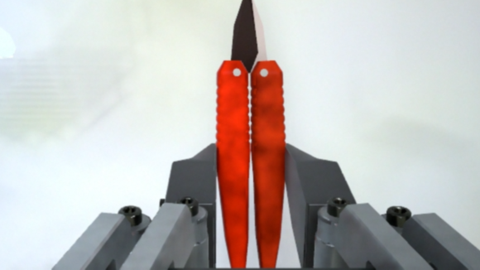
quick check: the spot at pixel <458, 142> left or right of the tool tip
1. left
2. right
2.
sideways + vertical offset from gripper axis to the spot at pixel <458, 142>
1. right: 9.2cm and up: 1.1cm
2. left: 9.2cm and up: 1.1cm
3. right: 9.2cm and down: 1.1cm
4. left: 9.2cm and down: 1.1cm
3.
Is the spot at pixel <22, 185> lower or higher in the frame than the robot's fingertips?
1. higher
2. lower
2.
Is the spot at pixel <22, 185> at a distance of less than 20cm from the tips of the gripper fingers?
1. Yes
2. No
1.
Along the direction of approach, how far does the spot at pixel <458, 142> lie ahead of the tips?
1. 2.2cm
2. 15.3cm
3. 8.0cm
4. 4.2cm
4.
